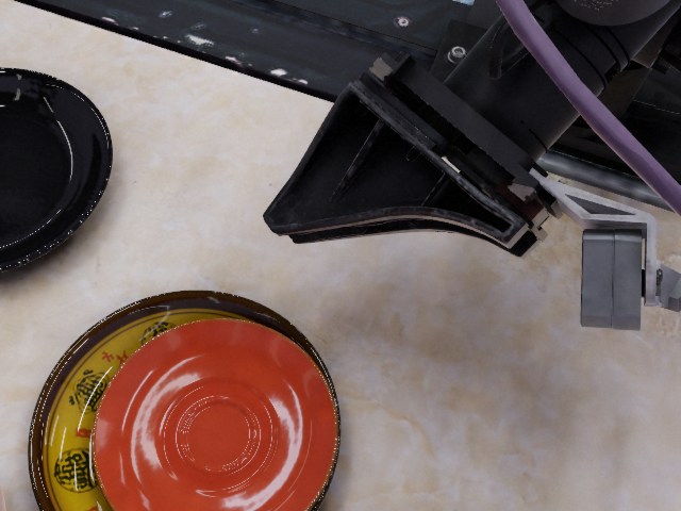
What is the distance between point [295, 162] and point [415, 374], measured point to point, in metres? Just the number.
0.159
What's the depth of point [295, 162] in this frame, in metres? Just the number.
0.497
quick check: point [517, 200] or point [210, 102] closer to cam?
point [517, 200]
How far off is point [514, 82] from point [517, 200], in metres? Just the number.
0.050
